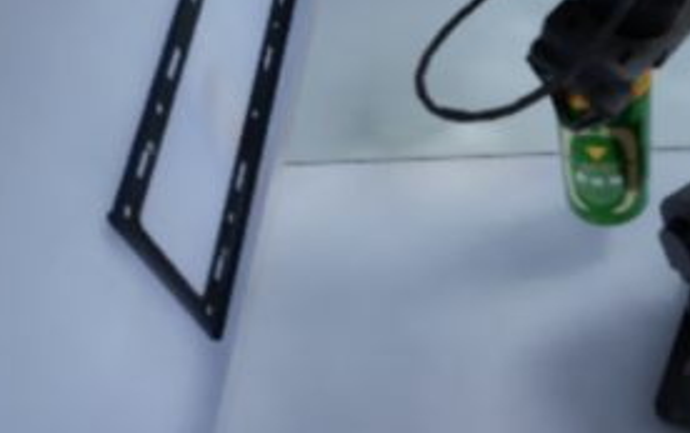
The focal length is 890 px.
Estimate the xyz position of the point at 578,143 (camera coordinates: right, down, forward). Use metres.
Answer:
(0.163, -0.051, 0.612)

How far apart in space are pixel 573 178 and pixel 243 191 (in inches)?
13.50

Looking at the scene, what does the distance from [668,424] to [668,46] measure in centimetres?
26.8

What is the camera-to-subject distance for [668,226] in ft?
1.86

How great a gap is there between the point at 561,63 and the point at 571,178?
0.491ft

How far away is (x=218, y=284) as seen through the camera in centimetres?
80.7

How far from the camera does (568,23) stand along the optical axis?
20.23 inches

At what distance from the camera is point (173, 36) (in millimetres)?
715

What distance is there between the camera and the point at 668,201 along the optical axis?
0.57 metres

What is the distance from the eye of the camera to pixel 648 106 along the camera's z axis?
0.59m

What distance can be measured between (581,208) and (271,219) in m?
0.29

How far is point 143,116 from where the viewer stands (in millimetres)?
676

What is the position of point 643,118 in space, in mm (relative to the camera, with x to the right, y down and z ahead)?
(203, -66, 594)

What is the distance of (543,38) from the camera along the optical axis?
0.52 meters
